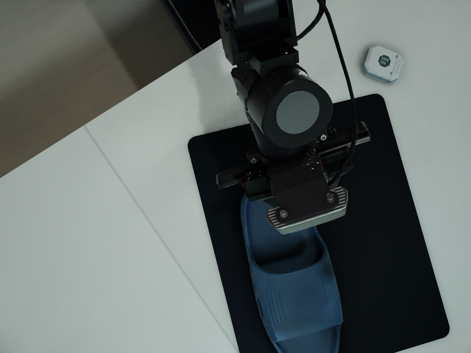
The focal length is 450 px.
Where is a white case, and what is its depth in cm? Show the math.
Position in the image: (380, 62)
Edges: (364, 56), (401, 71)
Size in the image = √((401 - 364)² + (71 - 56)²) = 40 px
Actual size ≈ 5.6 cm
Distance from the camera = focal length × actual size / size in the image = 450 × 5.6 / 40 = 63.0 cm
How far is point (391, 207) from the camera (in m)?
0.649
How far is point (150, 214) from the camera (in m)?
0.621
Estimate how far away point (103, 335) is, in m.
0.601
